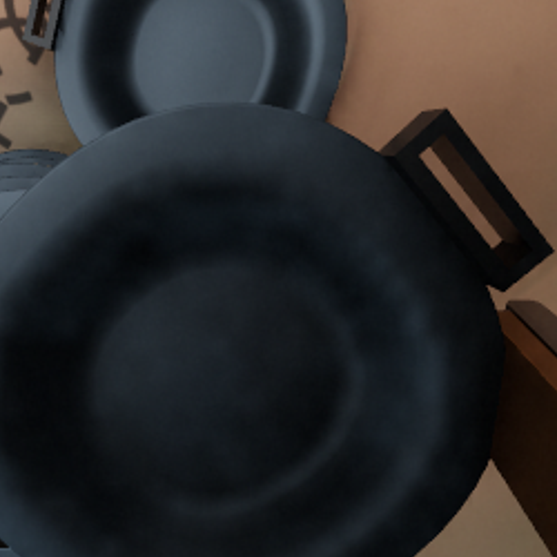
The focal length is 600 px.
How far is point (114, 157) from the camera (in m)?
0.058
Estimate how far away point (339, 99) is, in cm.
14.1
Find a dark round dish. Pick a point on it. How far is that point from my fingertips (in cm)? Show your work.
Where the fingertips would meet: pixel (215, 358), depth ≈ 7.6 cm
Dark round dish: pixel (228, 446), depth ≈ 7.7 cm
Forward = object depth - fingertip depth = 7.7 - 7.6 = 0.1 cm
Right of the fingertips ≈ 0.2 cm
Down from the fingertips ≈ 1.1 cm
Distance = √(forward² + right² + down²) = √(0.1² + 0.2² + 1.1²) = 1.1 cm
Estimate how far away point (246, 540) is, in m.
0.078
